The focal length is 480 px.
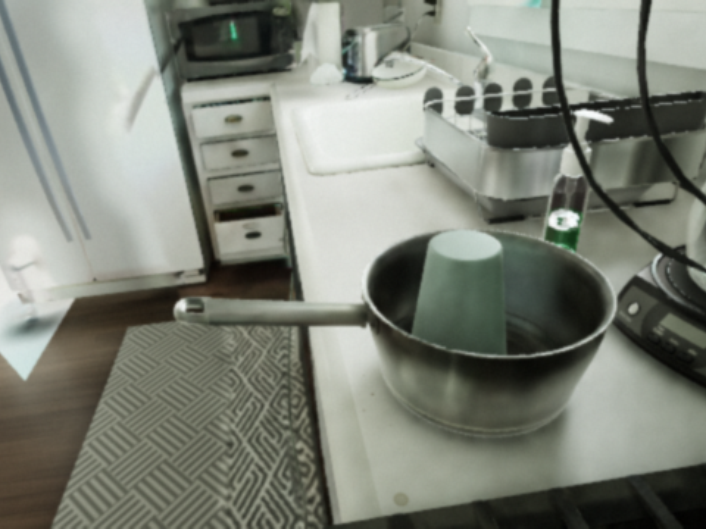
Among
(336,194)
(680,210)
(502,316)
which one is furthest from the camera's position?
(336,194)

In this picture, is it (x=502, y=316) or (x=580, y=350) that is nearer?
(x=580, y=350)

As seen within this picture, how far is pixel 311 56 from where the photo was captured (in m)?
1.96

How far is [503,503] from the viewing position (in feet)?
1.02

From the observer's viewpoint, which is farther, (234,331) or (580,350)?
(234,331)

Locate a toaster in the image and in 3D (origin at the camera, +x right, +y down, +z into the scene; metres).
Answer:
[374, 52], at (0.073, -0.766, 1.756)

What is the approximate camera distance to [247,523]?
50.10 inches

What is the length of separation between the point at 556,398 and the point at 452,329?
0.09 metres

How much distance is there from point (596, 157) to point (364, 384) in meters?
0.45

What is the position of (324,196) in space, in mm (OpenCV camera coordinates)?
(-53, -123, 862)

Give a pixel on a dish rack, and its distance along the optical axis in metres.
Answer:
[503, 178], 0.665 metres

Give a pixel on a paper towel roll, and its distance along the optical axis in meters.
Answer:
[315,37], 1.845 meters

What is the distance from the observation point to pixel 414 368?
1.192 feet

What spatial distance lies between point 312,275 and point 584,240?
1.197ft

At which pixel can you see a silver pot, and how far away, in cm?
[484,394], 34.9 cm

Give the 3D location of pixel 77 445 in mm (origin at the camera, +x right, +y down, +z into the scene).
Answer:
(-905, 596, 1511)

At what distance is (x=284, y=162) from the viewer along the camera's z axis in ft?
3.51

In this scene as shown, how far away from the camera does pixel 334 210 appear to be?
0.80 meters

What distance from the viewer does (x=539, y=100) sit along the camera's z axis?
1.22 meters

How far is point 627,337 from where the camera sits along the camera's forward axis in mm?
491

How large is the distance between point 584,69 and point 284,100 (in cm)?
94.7
